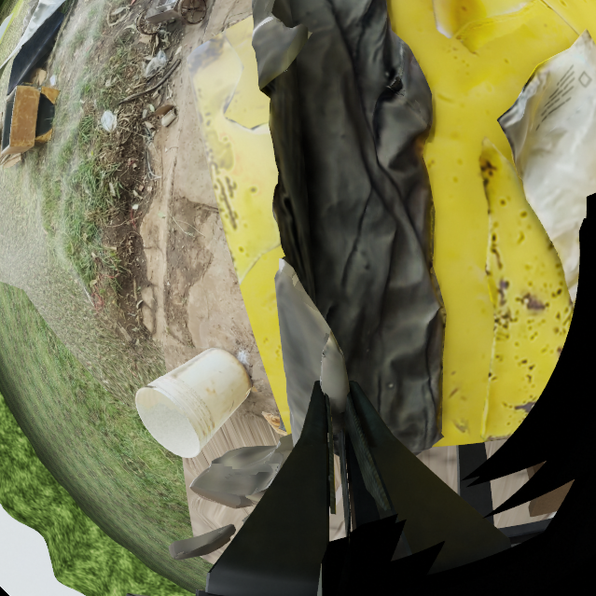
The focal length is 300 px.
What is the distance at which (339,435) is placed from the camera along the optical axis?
0.102 m

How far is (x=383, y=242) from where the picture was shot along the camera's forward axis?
0.165 m

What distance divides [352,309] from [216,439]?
1.621 metres

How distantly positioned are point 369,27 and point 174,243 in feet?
4.140

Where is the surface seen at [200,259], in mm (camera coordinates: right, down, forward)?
(-402, -155, 1182)

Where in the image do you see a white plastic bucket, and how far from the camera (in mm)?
(219,381), 1094 mm

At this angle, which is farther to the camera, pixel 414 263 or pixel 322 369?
pixel 414 263

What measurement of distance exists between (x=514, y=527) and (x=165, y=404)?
124.4 cm

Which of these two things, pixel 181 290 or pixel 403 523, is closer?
pixel 403 523

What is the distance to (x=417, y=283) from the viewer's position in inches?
6.48

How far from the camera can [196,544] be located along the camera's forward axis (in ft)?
0.554

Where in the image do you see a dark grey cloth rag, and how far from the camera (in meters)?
(383, 305), 0.176 meters

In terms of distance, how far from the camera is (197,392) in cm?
98.2

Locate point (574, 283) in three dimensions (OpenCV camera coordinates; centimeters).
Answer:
(16.4, -0.5, 12.4)

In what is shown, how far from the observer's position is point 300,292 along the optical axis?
0.120 m

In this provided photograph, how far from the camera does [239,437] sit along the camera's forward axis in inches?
55.94

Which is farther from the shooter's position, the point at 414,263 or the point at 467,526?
the point at 414,263

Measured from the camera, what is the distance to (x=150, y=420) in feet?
3.420
